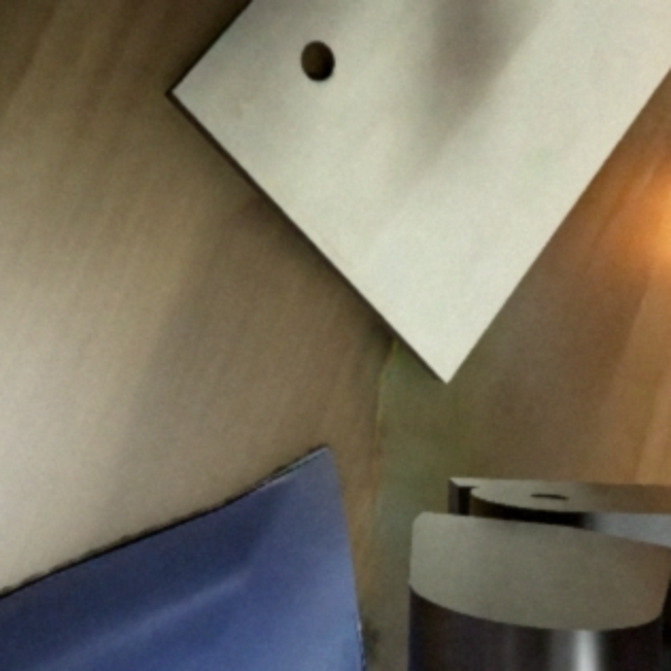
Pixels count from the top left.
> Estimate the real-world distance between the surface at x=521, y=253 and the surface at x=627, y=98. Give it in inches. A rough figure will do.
2 inches
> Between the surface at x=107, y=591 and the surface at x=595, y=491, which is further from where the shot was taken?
The surface at x=107, y=591
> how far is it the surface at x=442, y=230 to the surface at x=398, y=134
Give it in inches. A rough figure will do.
1 inch
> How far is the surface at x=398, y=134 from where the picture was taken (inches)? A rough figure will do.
8 inches
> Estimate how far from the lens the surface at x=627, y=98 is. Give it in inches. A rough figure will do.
10 inches
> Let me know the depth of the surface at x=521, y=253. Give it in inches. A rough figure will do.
9 inches
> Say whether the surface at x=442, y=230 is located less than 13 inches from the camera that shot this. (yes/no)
Yes
